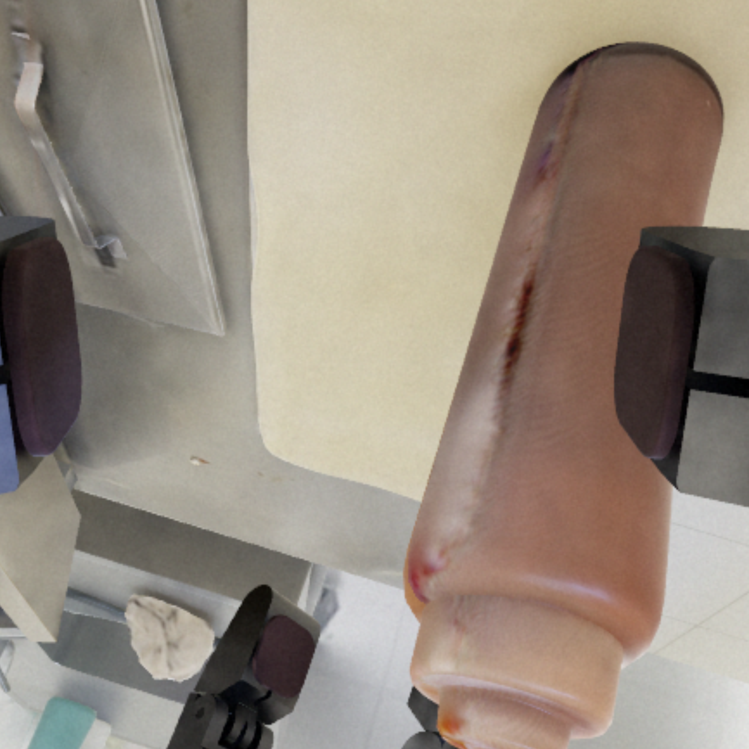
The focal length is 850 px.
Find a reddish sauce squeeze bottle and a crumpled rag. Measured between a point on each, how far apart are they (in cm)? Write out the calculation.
Reddish sauce squeeze bottle: at (585, 505), depth ≈ 20.7 cm
Crumpled rag: at (165, 628), depth ≈ 109.7 cm
Difference in the image plane ≈ 38.5 cm
Depth difference = 109.7 - 20.7 = 89.0 cm
Distance = √(difference in the image plane² + depth difference²) = √(38.5² + 89.0²) = 97.0 cm
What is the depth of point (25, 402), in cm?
11.6
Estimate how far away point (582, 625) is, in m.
0.203
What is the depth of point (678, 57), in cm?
29.5
